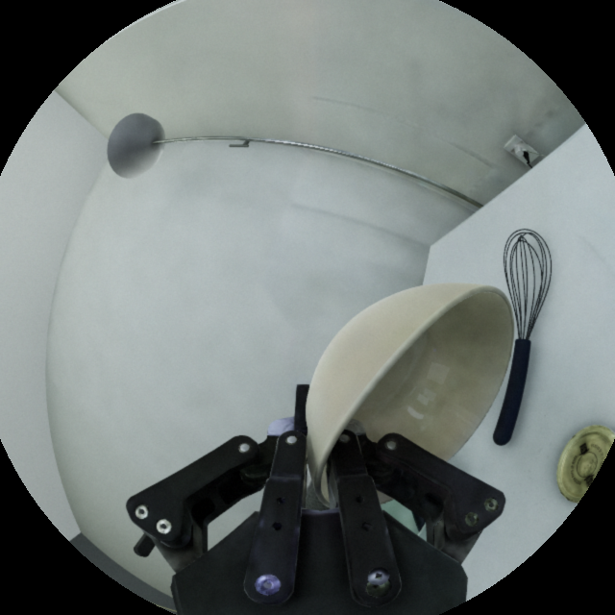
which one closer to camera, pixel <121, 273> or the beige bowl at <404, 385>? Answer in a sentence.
Comparing pixel <121, 273> and the beige bowl at <404, 385>, the smaller distance from the camera belongs to the beige bowl at <404, 385>.
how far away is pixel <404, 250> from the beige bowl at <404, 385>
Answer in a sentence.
Between the beige bowl at <404, 385> and pixel <404, 250>, the distance is 775 millimeters.
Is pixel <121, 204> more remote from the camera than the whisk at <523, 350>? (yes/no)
Yes.
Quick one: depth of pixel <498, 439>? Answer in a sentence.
Looking through the camera, pixel <498, 439> is about 159 millimeters away.
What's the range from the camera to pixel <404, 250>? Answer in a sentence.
The camera is separated from pixel <404, 250> by 829 millimeters.
